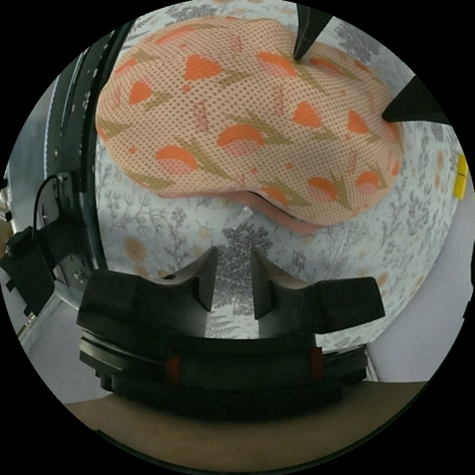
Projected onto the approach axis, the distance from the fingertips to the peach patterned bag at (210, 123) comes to 1.3 inches.
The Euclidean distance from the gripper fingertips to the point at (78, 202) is 9.4 inches.
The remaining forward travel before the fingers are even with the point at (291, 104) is 1.7 inches.
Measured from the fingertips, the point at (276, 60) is 6.0 inches away.
